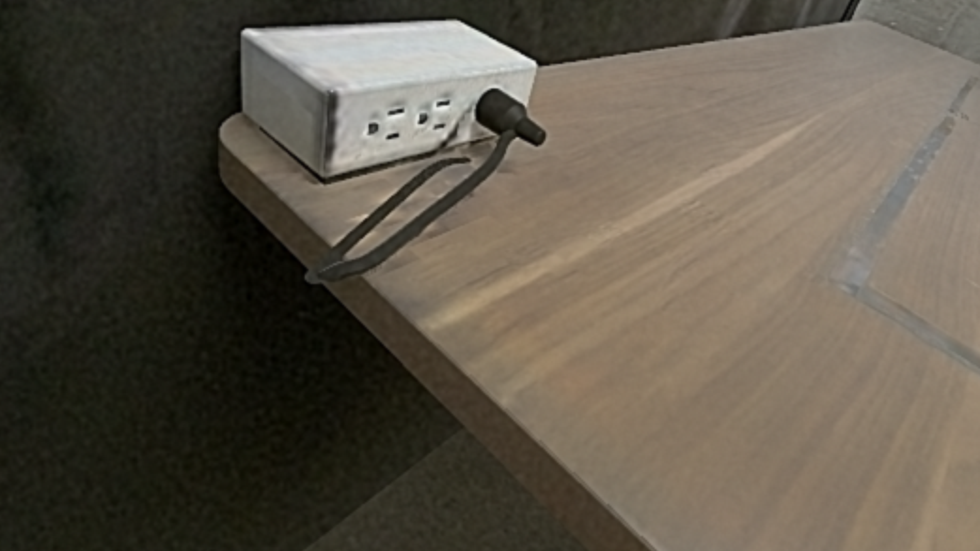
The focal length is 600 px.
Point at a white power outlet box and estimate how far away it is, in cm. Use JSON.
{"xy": [362, 110], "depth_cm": 26.3}
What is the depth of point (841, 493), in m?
0.210
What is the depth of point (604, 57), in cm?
55.9
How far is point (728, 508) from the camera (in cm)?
19.2
